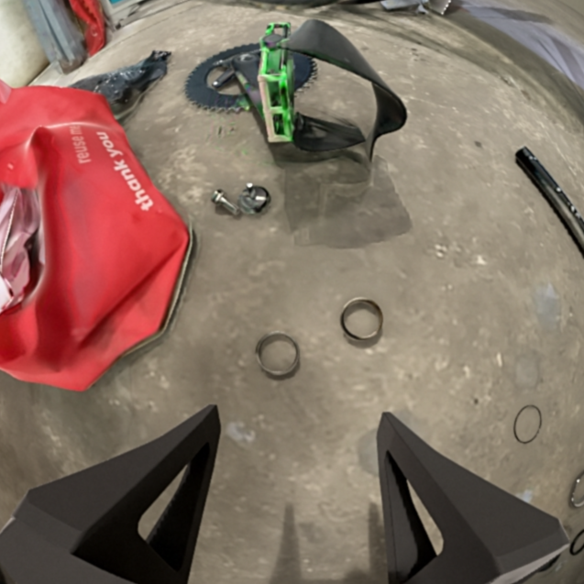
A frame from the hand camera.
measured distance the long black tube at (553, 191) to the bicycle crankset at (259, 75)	341 mm.
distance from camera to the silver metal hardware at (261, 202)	269 mm.
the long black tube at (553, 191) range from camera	242 mm.
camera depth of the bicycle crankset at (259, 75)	167 mm.
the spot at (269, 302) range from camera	249 mm.
